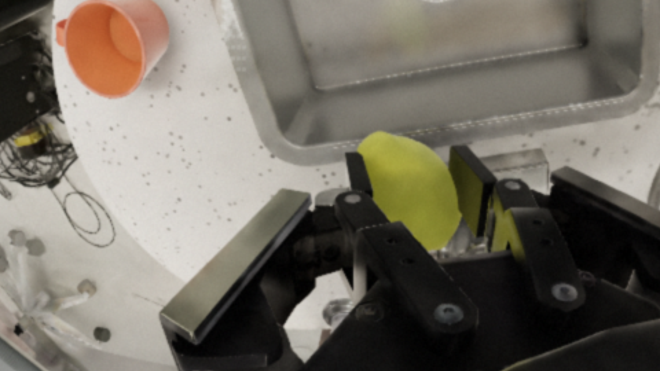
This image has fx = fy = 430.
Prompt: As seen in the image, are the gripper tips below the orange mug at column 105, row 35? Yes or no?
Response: Yes.

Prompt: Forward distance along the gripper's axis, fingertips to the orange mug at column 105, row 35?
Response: Roughly 9.7 centimetres.

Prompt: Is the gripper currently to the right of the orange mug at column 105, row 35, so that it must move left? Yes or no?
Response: Yes.

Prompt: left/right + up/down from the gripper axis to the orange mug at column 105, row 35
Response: 16.7 centimetres left / 4.5 centimetres up.

